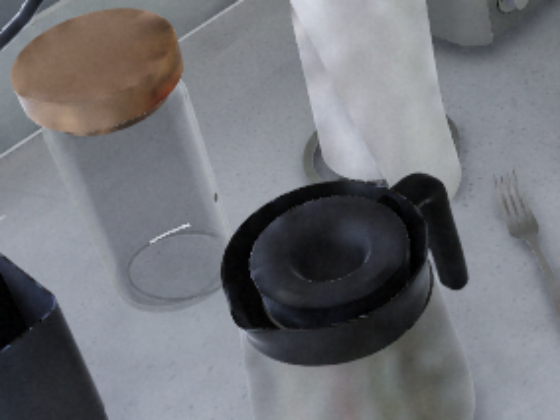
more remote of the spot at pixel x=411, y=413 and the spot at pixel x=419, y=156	the spot at pixel x=419, y=156
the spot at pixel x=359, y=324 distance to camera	67.5 centimetres
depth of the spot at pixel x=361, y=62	90.3 centimetres
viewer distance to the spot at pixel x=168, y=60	83.6 centimetres
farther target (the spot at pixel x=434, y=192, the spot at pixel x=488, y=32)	the spot at pixel x=488, y=32
